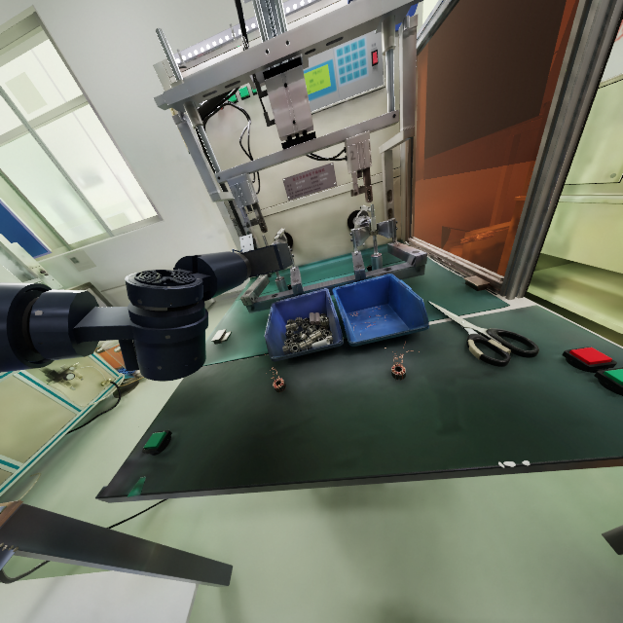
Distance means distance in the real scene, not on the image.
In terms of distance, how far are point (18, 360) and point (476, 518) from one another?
3.416 feet

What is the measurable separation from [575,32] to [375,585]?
1.102 meters

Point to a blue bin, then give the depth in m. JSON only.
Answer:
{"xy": [277, 313], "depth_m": 0.396}

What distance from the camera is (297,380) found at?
0.291m

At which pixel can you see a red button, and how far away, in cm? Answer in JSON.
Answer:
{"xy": [590, 359], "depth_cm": 19.8}

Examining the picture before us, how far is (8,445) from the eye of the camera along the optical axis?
1.006m

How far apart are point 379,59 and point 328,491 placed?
133.2cm

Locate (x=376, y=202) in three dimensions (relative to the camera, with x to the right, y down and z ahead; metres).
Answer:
(0.214, -0.359, 0.627)

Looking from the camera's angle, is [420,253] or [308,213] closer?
[420,253]

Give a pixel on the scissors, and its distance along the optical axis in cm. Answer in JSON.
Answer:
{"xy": [500, 344], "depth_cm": 24.7}

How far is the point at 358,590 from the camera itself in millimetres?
533

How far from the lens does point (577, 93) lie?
0.196 m

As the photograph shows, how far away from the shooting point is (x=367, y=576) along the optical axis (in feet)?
1.796

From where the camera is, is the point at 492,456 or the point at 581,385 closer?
the point at 492,456

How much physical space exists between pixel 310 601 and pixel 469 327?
87.3 centimetres

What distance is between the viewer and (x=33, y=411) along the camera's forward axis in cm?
110.4

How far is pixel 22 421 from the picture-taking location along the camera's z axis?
1.063m

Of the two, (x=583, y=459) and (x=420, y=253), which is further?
(x=420, y=253)

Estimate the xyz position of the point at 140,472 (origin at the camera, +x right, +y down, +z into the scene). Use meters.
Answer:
(-0.211, 0.199, 0.234)

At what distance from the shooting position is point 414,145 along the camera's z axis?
1.718ft
